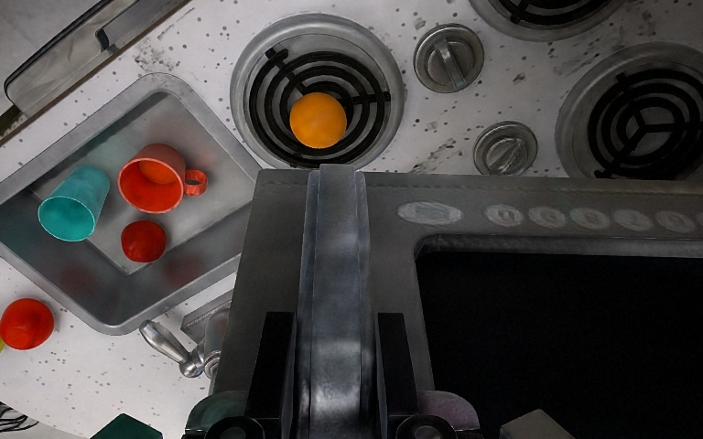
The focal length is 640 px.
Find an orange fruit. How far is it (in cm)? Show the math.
Position in the image: (309, 121)
Opposite edges: (290, 120), (346, 120)
Size in pixels = 346 − 290 = 56 px
True size ≈ 4.1 cm
Depth = focal length × true size / size in pixels = 640 × 4.1 / 56 = 46.9 cm
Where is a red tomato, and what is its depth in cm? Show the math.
Position in the image: (33, 315)
Opposite edges: (27, 298), (27, 349)
Size in pixels = 349 − 298 = 51 px
True size ≈ 4.7 cm
Depth = focal length × true size / size in pixels = 640 × 4.7 / 51 = 59.0 cm
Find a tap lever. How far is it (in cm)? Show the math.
Position in the image: (166, 338)
Opposite edges: (144, 320), (202, 372)
Size in pixels = √((202 − 144)² + (372 − 320)²) = 78 px
True size ≈ 7.4 cm
Depth = focal length × true size / size in pixels = 640 × 7.4 / 78 = 60.7 cm
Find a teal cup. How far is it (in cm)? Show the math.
Position in the image: (58, 218)
Opposite edges: (51, 234), (107, 175)
Size in pixels = √((107 − 51)² + (234 − 175)²) = 81 px
True size ≈ 7.6 cm
Depth = focal length × true size / size in pixels = 640 × 7.6 / 81 = 60.0 cm
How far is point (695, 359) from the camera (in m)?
0.197
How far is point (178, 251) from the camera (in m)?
0.652
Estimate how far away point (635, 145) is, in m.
0.506
